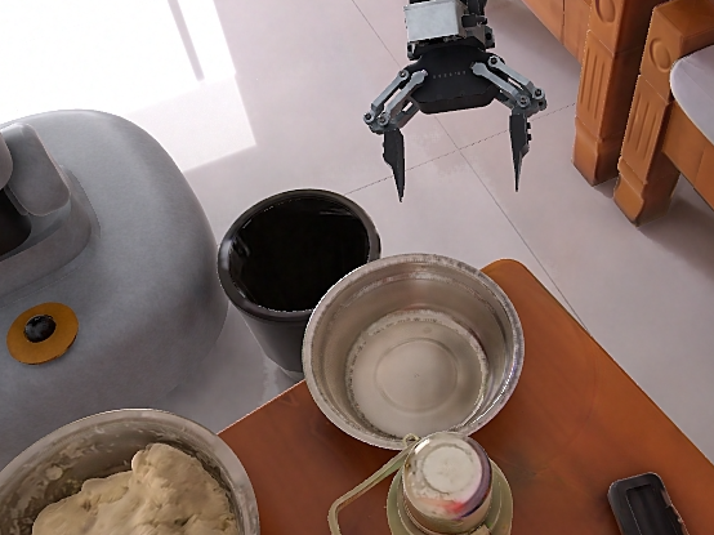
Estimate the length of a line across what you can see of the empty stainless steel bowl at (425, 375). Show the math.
Actual size ≈ 21.8 cm
Opposite edges: (304, 373), (520, 325)
Size in pixels = √((520 - 304)² + (373 - 325)²) = 221 px
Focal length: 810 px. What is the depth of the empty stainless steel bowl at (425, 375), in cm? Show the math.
Distance from the camera = focal length · actual size / size in pixels = 810 · 21.8 / 221 = 79.9 cm
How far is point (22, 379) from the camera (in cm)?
109.9
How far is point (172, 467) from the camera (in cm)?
73.3
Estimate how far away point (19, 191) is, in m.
1.032
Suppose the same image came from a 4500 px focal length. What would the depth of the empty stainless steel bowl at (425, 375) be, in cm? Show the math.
Distance from the camera = focal length · actual size / size in pixels = 4500 · 21.8 / 221 = 443.9 cm
